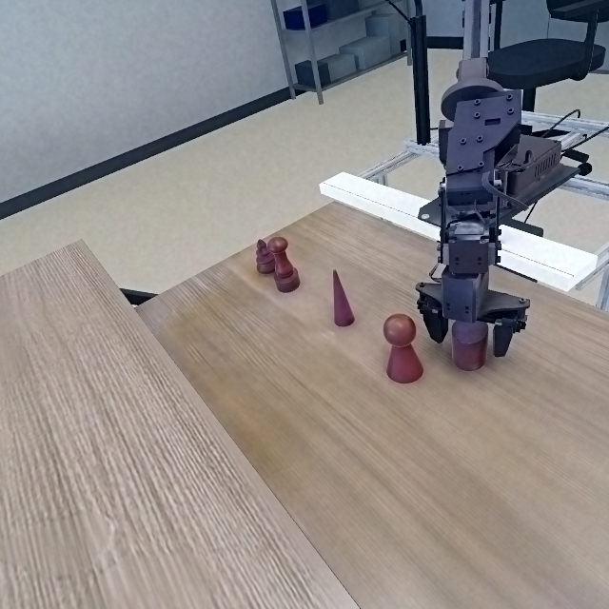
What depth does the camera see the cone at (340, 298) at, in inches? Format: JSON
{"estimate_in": 21.4}
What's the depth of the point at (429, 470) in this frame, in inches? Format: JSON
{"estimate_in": 15.7}
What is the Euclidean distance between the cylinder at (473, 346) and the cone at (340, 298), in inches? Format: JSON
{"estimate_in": 6.3}
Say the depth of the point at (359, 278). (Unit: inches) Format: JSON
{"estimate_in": 24.9}
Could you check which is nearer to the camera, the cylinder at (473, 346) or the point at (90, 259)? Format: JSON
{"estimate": "cylinder at (473, 346)"}
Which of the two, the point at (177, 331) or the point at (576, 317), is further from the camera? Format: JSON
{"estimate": "point at (177, 331)"}
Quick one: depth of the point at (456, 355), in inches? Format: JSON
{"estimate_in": 18.6}
